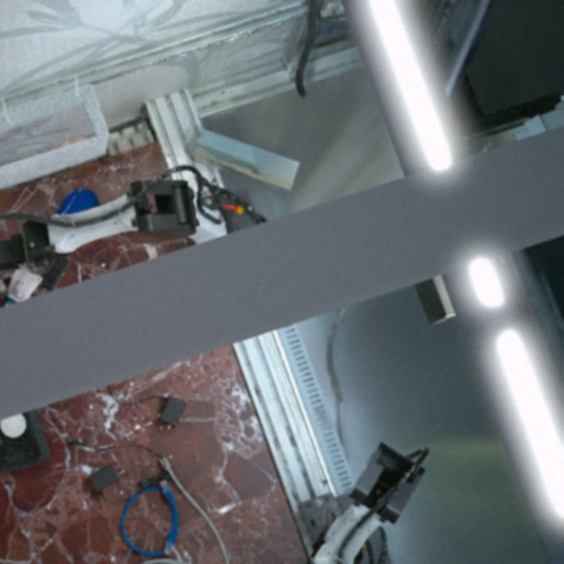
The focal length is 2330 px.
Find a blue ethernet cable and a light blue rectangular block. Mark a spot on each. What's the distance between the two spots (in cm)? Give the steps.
Blue ethernet cable: pixel (170, 499), depth ~ 431.9 cm
Light blue rectangular block: pixel (230, 158), depth ~ 442.8 cm
Offset across the image ~ 64.9 cm
Depth offset = 442.8 - 431.9 = 10.9 cm
Distance = sqrt(offset across the image**2 + depth offset**2) = sqrt(64.9**2 + 10.9**2) = 65.8 cm
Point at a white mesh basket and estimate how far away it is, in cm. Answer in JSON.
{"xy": [81, 149], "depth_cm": 413.3}
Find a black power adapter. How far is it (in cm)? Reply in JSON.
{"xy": [171, 414], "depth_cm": 434.0}
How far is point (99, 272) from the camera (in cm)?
441.4
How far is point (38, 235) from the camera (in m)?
4.093
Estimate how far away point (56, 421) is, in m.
4.354
